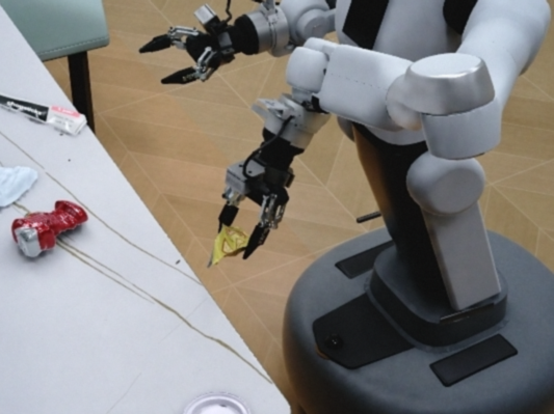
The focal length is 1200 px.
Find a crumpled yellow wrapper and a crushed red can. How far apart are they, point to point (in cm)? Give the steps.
Crumpled yellow wrapper: pixel (226, 247), depth ~ 181.4 cm
Crushed red can: pixel (69, 215), depth ~ 191.6 cm
Offset in the image plane ~ 25.4 cm
Depth offset = 191.6 - 181.4 = 10.2 cm
Distance = sqrt(offset in the image plane**2 + depth offset**2) = sqrt(25.4**2 + 10.2**2) = 27.4 cm
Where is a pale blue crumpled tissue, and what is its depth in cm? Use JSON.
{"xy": [9, 184], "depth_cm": 199.6}
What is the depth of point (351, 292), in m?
2.497
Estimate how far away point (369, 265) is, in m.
2.554
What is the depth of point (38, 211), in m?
1.975
